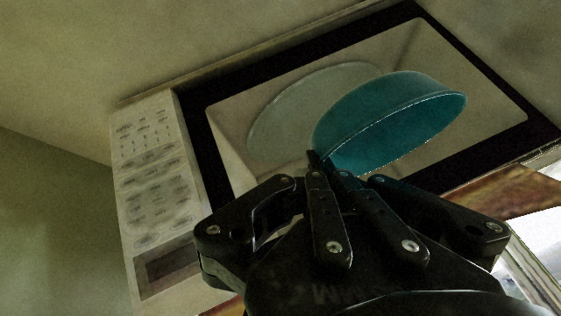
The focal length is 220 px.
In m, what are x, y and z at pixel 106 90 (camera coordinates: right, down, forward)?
(-0.242, -0.093, 0.310)

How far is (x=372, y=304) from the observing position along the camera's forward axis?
0.135ft

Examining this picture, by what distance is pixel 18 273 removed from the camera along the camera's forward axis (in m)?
0.244

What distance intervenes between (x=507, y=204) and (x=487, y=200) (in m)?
0.018

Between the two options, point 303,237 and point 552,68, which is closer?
point 303,237

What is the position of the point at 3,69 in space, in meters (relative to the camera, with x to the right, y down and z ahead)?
(-0.302, -0.096, 0.243)

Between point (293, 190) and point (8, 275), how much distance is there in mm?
333

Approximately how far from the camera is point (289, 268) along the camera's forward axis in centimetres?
7.3

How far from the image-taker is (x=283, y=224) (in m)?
0.123

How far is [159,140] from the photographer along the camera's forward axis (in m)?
0.277

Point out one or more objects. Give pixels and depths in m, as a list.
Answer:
- blue bowl [378,140]: 0.223 m

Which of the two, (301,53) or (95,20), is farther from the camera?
(301,53)

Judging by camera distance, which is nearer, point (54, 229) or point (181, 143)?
point (181, 143)

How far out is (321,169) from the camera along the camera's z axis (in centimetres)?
13.7

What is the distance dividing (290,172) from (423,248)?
1.867ft

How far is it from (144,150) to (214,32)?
7.12 inches

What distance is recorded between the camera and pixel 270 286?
6.7cm

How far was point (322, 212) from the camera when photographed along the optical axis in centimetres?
8.8
